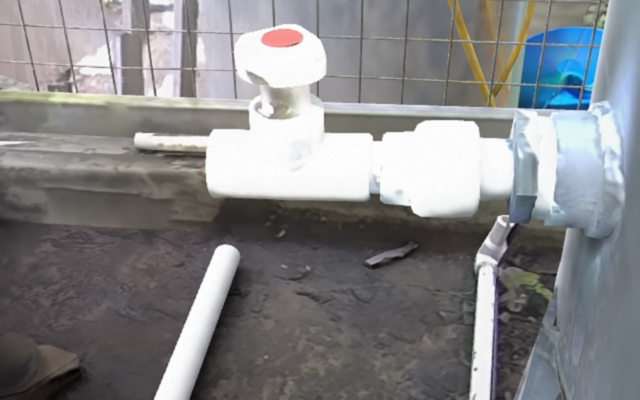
Give the depth of the thin pipe at (481, 369) relative to the camera.
Answer:
Approximately 83.2 cm.
Give the depth of the grey scrap at (403, 251) relative to the camera.
Answer:
Approximately 104.1 cm.
Give the depth of the white valve at (283, 114) relative to the camera.
Answer:
Approximately 45.2 cm.
Give the depth of the spot at (631, 241) relative to the camera.
Answer:
Approximately 42.4 cm.
